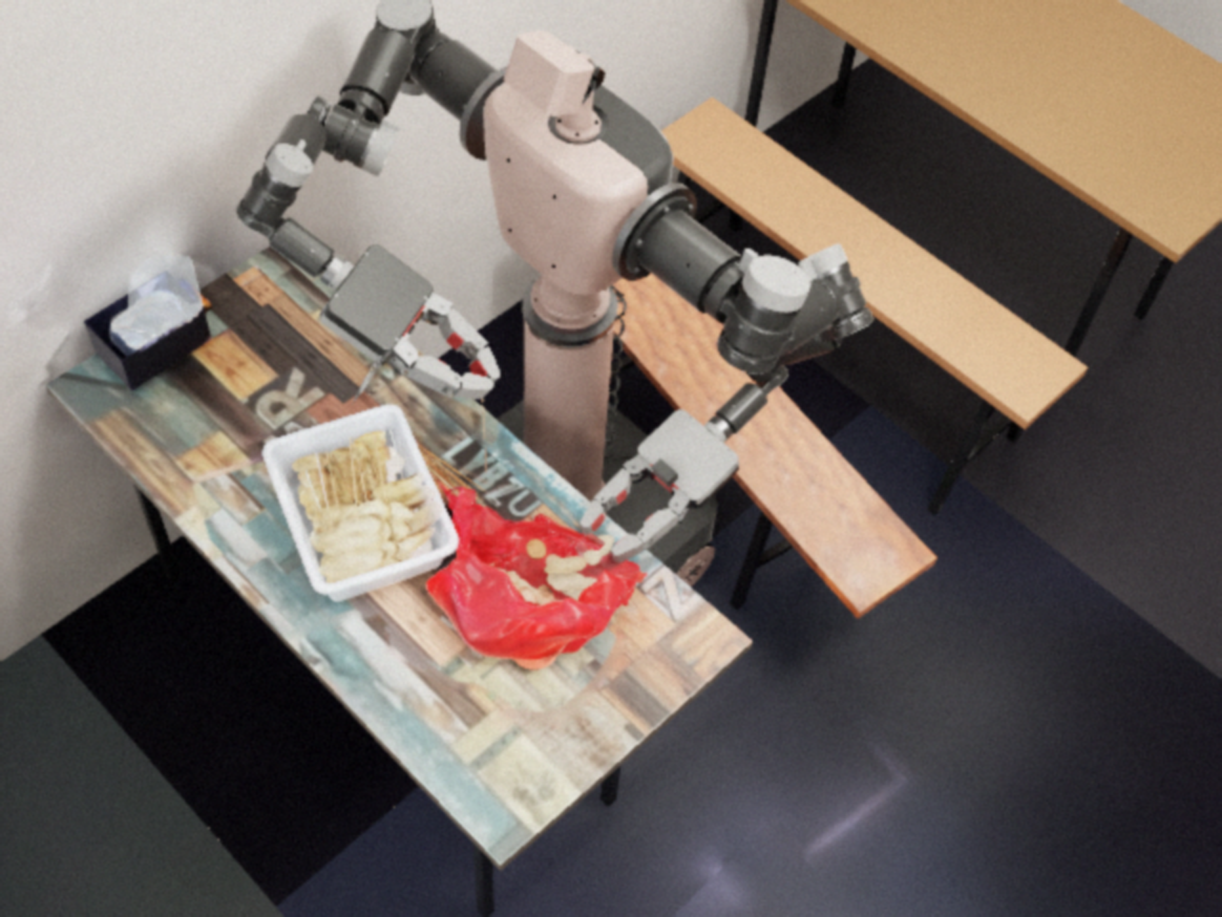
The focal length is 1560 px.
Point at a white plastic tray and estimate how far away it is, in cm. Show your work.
Pixel: (348, 428)
Edges: (290, 528), (431, 474)
Size in pixels = √((431 − 290)² + (528 − 474)²) = 151 px
True size ≈ 24.5 cm
Distance from the camera = focal length × true size / size in pixels = 1560 × 24.5 / 151 = 253.1 cm
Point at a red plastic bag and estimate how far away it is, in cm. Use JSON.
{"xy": [545, 629], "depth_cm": 240.7}
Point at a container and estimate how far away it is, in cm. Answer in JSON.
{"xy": [144, 342], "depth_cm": 271.0}
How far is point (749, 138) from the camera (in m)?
3.60
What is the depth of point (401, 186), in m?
3.17
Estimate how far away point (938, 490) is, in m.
3.47
